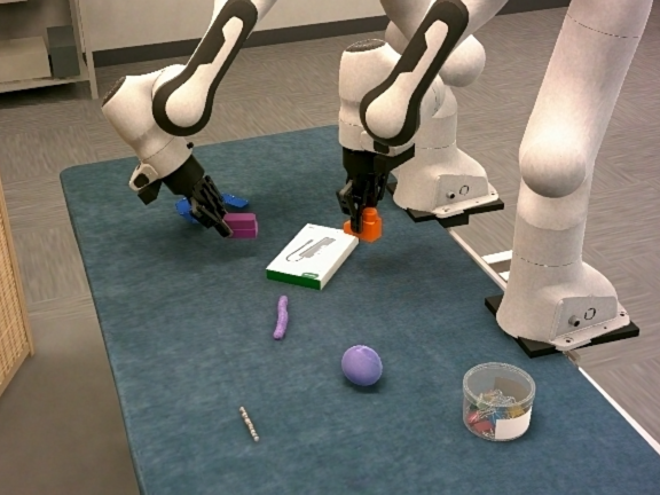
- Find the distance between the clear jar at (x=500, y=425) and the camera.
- about 4.5 ft
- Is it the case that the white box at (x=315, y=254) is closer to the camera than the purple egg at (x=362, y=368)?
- no
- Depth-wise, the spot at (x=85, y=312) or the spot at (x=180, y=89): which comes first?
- the spot at (x=180, y=89)
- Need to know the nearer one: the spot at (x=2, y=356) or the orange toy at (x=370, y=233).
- the orange toy at (x=370, y=233)
